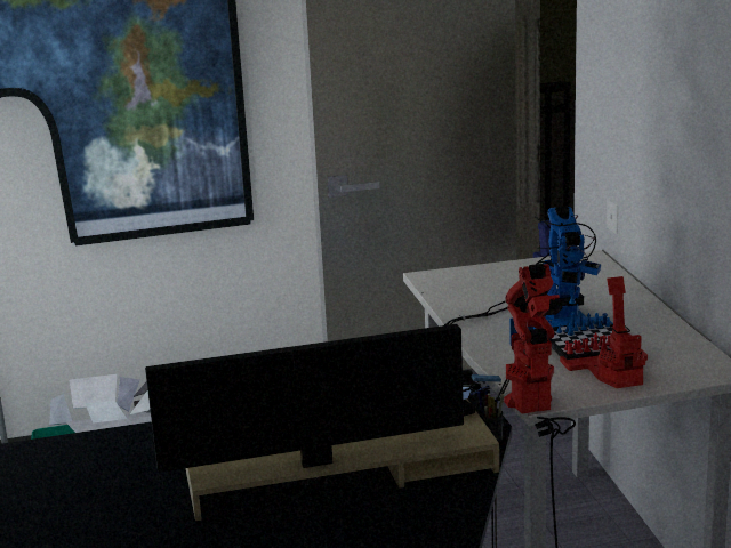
The distance from the camera to the monitor near (363, 392) is 7.8 feet.
The 3D distance between the monitor near (363, 392) and the spot at (452, 432) comes to 0.8 feet.
The estimated distance from the spot at (681, 49) to the spot at (154, 417) is 5.3 feet.
For the spot at (452, 432) versus the spot at (719, 325), closer to the camera is the spot at (452, 432).
Of the spot at (243, 505) and the spot at (588, 381), the more distant from the viewpoint is the spot at (588, 381).
Measured from the camera, the spot at (685, 160) is 9.9 feet away.
The spot at (681, 49) lies at roughly 9.8 feet from the camera.
